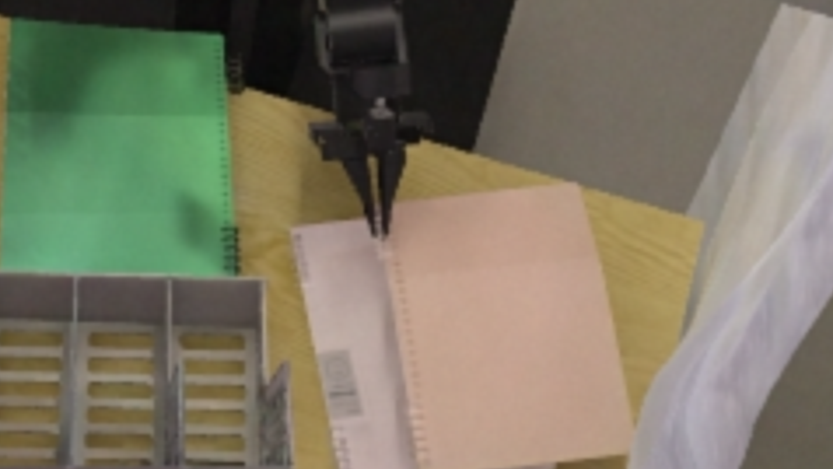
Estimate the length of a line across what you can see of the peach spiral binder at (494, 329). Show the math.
Real span ≈ 18.0 cm
Endpoints: (399, 345), (608, 311)
Span in the image = √((608 - 399)² + (345 - 311)²) = 212 px
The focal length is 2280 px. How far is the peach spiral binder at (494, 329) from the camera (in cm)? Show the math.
Depth = focal length · real span / span in the image = 2280 · 18.0 / 212 = 193.6 cm
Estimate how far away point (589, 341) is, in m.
1.919
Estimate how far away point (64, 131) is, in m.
2.098
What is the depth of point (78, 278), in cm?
193.3
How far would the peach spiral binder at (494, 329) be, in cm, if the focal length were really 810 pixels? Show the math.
Depth = focal length · real span / span in the image = 810 · 18.0 / 212 = 68.8 cm
